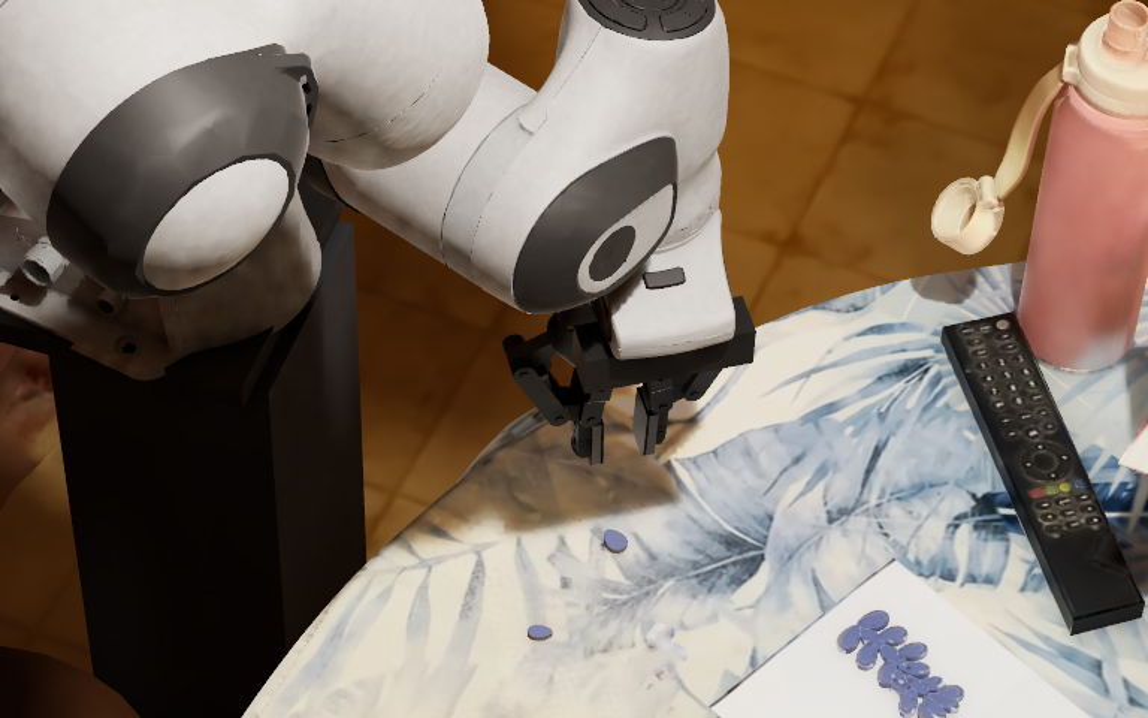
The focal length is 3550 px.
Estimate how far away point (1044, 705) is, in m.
1.914
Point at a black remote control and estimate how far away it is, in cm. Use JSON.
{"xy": [1032, 412], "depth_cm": 202.9}
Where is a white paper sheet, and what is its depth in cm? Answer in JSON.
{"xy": [764, 693], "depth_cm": 191.6}
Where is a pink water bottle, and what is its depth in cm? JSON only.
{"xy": [1097, 168], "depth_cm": 193.5}
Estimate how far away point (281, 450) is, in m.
2.109
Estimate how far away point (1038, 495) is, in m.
1.990
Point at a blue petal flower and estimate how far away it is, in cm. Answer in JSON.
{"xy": [890, 676], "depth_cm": 191.9}
